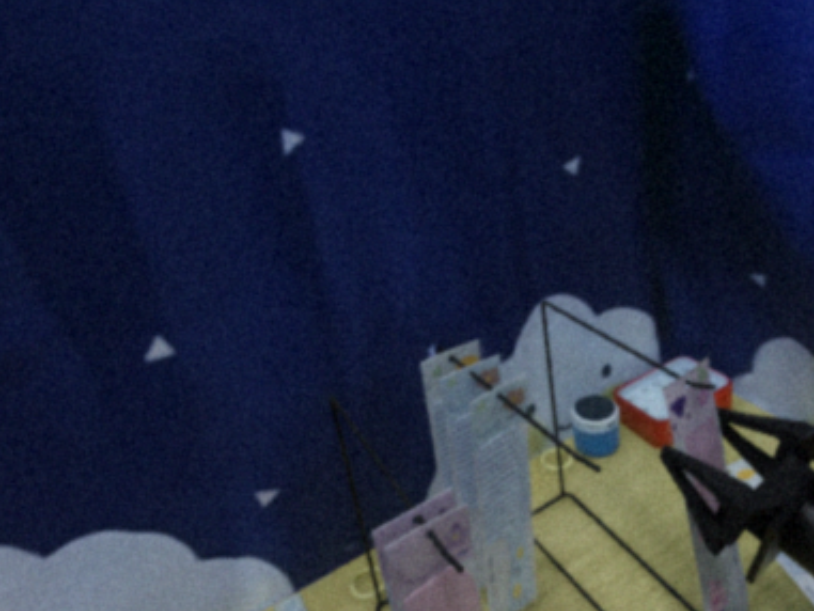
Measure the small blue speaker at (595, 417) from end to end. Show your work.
Real size ≈ 7.9 cm
Edge pixels: (595, 395), (595, 458)
Apparent size = 458 - 395 = 63 px
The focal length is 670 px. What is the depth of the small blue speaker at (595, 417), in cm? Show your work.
Depth = focal length * real size / apparent size = 670 * 7.9 / 63 = 84.0 cm
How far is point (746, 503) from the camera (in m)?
0.454
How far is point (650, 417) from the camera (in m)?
0.845
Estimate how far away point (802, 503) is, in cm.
45.5
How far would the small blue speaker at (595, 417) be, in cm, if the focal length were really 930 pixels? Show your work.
Depth = focal length * real size / apparent size = 930 * 7.9 / 63 = 116.6 cm
